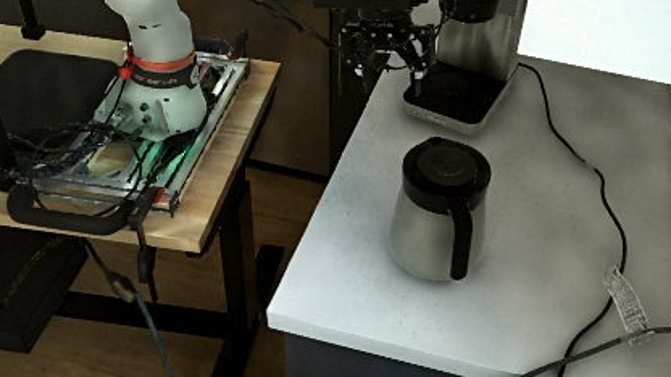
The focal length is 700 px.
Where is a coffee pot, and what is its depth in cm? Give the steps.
Position in the image: (445, 242)
Opposite edges: (427, 278), (457, 141)
Apparent size = √((457 − 427)² + (278 − 141)²) = 140 px
Physical size ≈ 21.5 cm
Distance = focal length × physical size ÷ apparent size = 700 × 21.5 ÷ 140 = 107.5 cm
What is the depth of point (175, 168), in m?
1.349
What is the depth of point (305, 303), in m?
1.038
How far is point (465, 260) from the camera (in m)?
1.005
